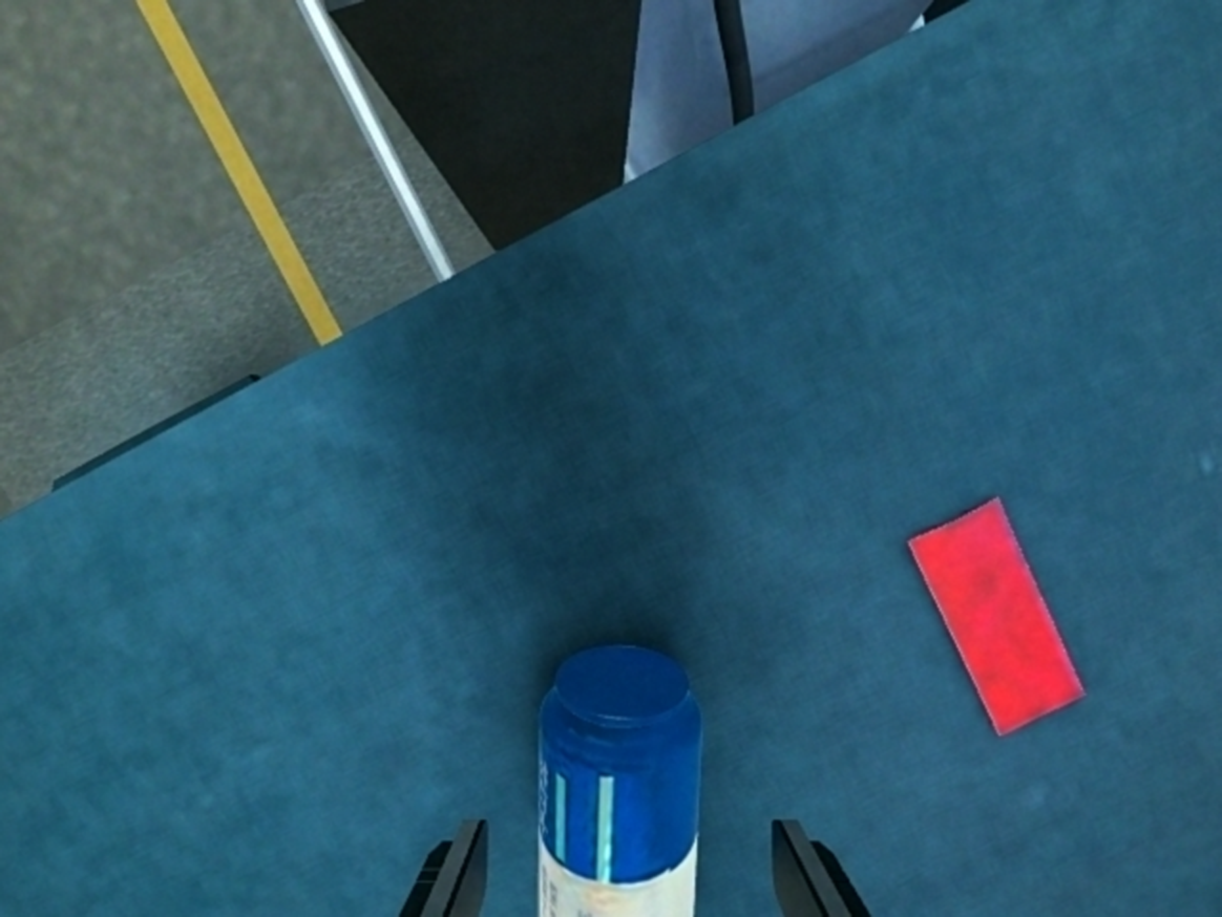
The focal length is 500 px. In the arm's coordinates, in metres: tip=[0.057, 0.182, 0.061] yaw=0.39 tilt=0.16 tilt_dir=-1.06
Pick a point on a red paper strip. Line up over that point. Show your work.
Red paper strip: at (995, 597)
Spot straight below the gripper: (626, 792)
Gap right in the picture ≈ 0.177 m
Gap up in the picture ≈ 0.044 m
Picture right, in the arm's axes = (cos(yaw), sin(yaw)) = (cos(0.39), sin(0.39)) = (0.925, 0.380)
Picture up, in the arm's axes = (-sin(yaw), cos(yaw)) = (-0.380, 0.925)
Move = gap right × picture right + gap up × picture up = 0.177 × (0.925, 0.380) + 0.044 × (-0.380, 0.925) = (0.147, 0.108) m
Goal = tip + move = (0.057, 0.182) + (0.147, 0.108) = (0.204, 0.290) m
Distance to move = √(0.147² + 0.108²) = 0.182 m
Lined up before the move (within 0.02 m)? 0.182 ≥ 0.02, so no
